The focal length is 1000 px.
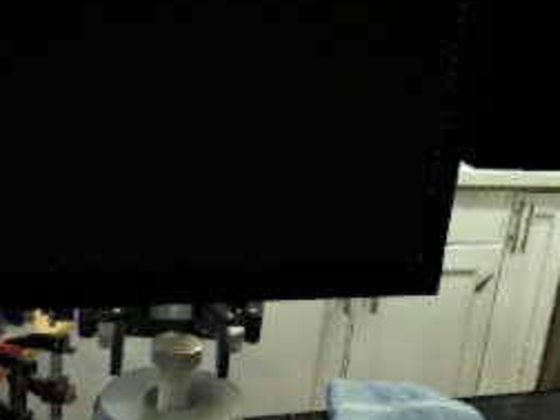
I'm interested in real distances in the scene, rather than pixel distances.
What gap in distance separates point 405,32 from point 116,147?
0.455 feet

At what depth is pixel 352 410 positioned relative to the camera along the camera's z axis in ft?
4.25

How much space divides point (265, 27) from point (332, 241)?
108 millimetres

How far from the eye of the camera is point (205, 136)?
44.5cm

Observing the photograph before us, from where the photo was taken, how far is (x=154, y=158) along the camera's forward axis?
441 mm

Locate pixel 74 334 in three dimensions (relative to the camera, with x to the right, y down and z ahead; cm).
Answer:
(-48.0, 29.5, 243.2)

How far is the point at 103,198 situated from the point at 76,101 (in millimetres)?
44

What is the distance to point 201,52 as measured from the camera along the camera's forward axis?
43.2 centimetres

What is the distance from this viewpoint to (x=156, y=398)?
0.75 m

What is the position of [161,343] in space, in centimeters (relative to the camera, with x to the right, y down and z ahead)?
(-8.2, 9.4, 71.6)

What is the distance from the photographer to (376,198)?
48.2 centimetres

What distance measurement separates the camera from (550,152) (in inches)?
20.08

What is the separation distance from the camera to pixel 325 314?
263.5 centimetres

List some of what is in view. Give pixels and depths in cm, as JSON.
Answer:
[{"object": "paper towel roll", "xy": [174, 358], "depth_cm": 70.4}]
